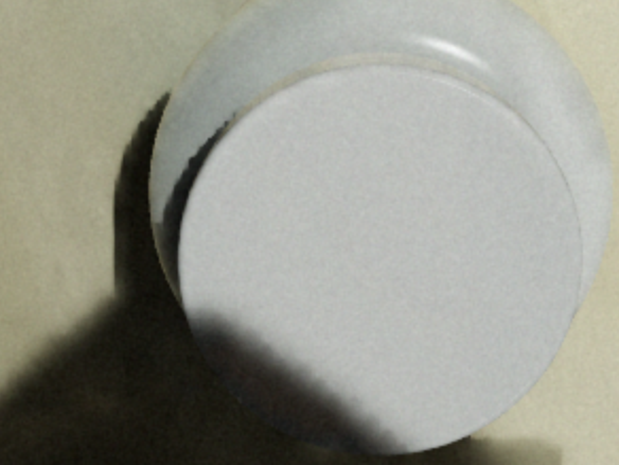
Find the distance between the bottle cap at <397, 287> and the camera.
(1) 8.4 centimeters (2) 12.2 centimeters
(2) 12.2 centimeters
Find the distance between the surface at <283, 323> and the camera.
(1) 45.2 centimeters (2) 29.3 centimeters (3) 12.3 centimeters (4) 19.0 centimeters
(3) 12.3 centimeters
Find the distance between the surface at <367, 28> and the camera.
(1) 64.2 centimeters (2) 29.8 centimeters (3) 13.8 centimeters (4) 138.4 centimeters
(3) 13.8 centimeters
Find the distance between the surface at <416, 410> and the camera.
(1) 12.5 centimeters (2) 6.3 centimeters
(1) 12.5 centimeters
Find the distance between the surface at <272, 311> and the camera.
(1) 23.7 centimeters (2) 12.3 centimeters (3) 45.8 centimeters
(2) 12.3 centimeters
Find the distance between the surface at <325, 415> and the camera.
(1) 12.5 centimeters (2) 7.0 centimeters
(1) 12.5 centimeters
